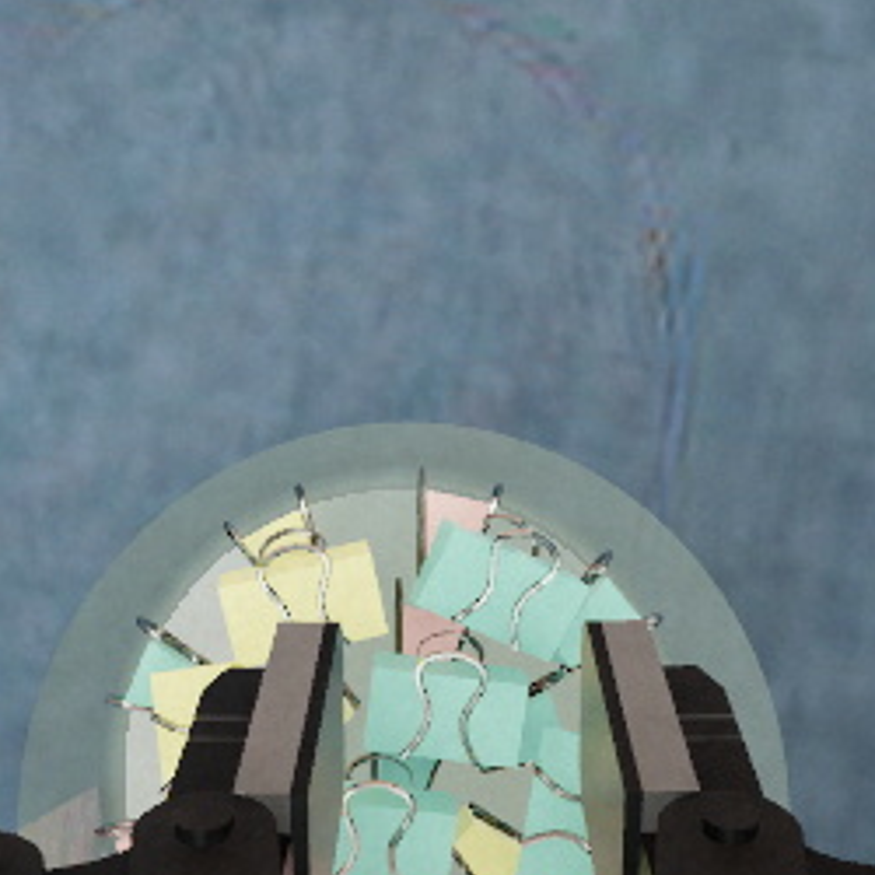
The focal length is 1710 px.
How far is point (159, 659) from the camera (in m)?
0.236
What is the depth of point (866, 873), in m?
0.144
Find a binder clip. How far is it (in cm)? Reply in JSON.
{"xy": [470, 715], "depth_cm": 23.0}
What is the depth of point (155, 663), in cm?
23.6
